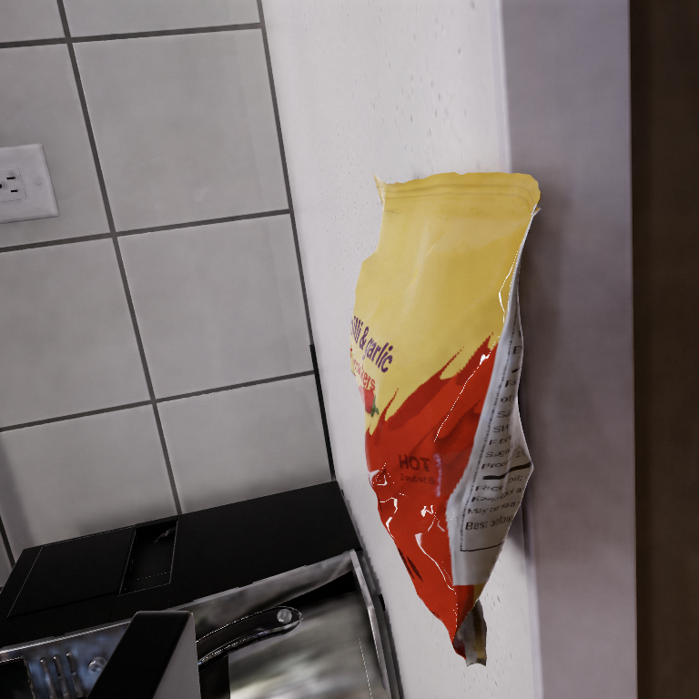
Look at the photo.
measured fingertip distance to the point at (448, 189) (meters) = 0.128
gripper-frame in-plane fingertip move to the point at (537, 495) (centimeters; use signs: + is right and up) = +3.3, -3.0
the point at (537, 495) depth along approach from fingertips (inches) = 3.8
